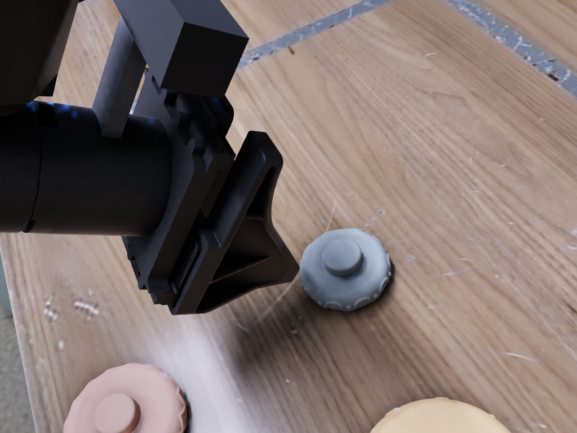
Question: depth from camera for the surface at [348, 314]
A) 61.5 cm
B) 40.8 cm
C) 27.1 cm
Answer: B

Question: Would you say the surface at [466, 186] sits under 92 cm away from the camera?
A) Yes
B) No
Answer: A

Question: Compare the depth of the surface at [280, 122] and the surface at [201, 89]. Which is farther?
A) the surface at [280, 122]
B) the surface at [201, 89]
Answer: A

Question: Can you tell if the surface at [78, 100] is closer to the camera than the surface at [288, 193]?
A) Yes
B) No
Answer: B

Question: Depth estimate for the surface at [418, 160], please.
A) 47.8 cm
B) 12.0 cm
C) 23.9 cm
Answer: A

